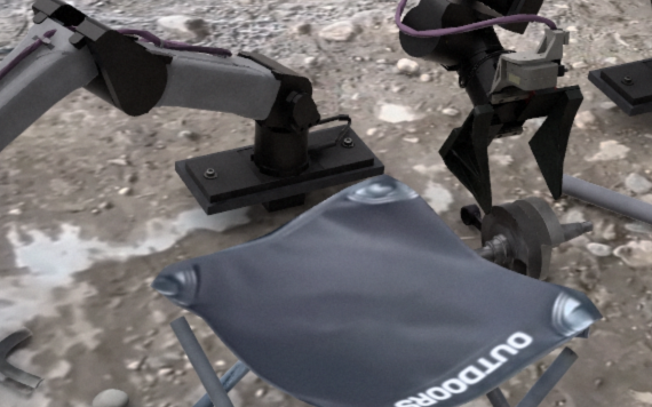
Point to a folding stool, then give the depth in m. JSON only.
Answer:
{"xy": [336, 292], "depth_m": 1.507}

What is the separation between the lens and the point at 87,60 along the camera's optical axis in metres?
1.55

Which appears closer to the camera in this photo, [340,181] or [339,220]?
[339,220]

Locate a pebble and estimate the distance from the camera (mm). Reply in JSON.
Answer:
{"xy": [105, 400], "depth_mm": 1641}

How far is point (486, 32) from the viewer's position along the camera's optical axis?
1.80 metres

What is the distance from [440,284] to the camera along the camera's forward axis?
1519 millimetres

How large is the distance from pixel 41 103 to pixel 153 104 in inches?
5.08

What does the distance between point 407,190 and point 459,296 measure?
14.3cm

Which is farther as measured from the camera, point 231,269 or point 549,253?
point 549,253

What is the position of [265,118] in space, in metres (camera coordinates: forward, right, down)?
(1.808, -0.066, -0.093)

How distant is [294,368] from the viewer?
141.3cm

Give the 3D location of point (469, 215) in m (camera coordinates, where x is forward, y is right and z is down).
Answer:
(1.926, 0.167, 0.014)

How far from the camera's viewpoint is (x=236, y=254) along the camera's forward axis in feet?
4.97

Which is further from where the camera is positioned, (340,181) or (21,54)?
(340,181)

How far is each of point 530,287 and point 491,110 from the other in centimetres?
27.8

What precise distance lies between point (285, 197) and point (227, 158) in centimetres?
8.3

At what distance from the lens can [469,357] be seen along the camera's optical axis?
1438 millimetres

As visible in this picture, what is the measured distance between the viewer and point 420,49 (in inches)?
68.83

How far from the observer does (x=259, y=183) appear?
1.88 meters
